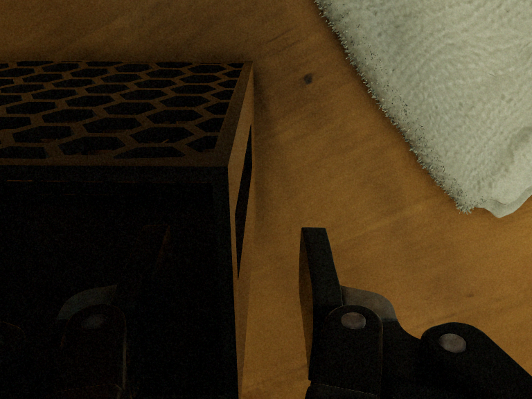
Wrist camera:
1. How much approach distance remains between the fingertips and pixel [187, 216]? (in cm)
~8.7cm
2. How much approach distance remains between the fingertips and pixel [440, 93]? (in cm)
~9.5cm
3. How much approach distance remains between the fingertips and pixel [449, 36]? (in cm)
~9.9cm
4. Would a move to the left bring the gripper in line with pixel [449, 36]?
nope
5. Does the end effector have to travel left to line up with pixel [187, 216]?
yep
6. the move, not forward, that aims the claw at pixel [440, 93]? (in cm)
8.6cm to the right, then 2.2cm up
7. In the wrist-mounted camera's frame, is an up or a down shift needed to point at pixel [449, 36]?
up
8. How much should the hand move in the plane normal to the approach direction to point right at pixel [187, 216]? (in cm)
3.0cm to the left, then 3.5cm down
